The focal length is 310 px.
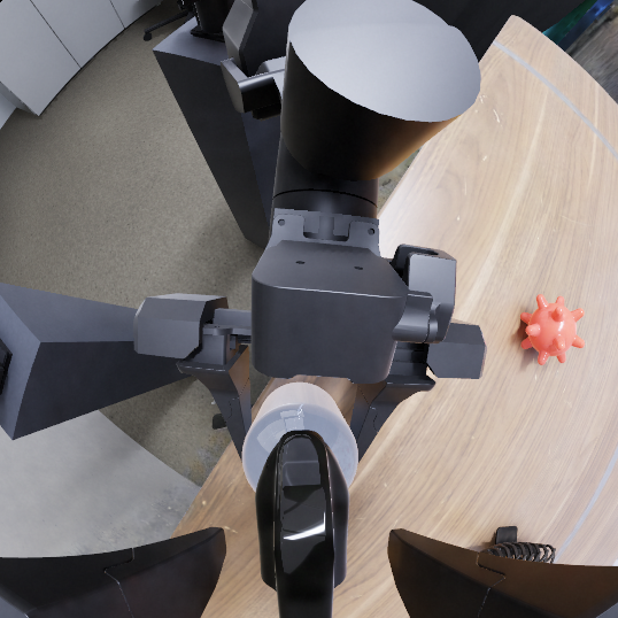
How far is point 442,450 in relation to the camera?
24.4cm

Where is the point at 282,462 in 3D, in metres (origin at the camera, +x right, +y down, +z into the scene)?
(-0.007, 0.040, 0.075)

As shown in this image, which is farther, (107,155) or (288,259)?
(107,155)

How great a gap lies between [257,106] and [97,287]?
1.301 m

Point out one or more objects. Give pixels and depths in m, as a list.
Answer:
- red spiky ball (557, 323): 0.209 m

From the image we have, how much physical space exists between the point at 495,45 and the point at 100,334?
74.3 centimetres

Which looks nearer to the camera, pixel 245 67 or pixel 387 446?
pixel 245 67

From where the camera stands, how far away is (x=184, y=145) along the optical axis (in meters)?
1.172

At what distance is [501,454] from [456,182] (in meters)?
0.275

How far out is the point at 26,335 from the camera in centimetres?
23.8

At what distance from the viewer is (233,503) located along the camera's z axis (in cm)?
23.2

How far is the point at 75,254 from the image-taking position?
1109 mm

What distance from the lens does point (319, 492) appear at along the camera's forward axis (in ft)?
0.225

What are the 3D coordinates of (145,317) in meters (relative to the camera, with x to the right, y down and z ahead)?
(-0.079, 0.003, 0.137)

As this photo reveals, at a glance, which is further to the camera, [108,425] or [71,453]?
[108,425]

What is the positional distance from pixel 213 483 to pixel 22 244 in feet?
5.624

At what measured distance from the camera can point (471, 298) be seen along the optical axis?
0.258 meters

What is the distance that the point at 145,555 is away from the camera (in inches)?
1.78
